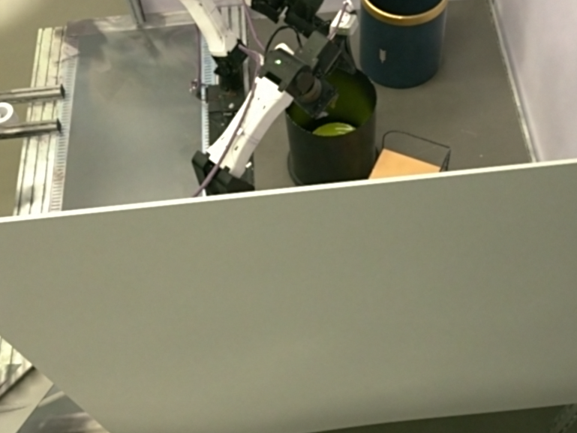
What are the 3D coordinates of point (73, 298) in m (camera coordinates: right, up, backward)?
(-0.280, -0.107, -1.000)

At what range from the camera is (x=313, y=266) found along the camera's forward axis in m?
0.973

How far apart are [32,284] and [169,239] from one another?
202 mm

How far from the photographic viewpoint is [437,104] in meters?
2.021

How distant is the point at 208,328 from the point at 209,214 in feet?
1.071

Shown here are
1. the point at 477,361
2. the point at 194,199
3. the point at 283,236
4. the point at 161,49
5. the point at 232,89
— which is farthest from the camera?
the point at 161,49

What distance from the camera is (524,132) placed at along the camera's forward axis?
6.459ft

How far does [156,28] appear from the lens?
88.40 inches

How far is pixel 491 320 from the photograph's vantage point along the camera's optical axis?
118.7cm

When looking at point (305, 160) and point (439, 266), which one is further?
point (305, 160)

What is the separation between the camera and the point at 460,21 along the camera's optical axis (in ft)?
7.113

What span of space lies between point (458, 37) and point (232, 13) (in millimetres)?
662

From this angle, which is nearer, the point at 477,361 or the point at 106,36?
the point at 477,361

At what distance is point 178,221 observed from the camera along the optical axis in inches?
33.57

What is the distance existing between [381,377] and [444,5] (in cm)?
97.5

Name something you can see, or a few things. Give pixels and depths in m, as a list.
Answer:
- wooden rack [398, 168]: 1.719 m
- blue trash bin [404, 14]: 2.123 m

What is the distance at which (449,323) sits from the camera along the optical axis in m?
1.185

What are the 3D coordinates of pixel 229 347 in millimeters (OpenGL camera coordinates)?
(-93, -207, -1196)
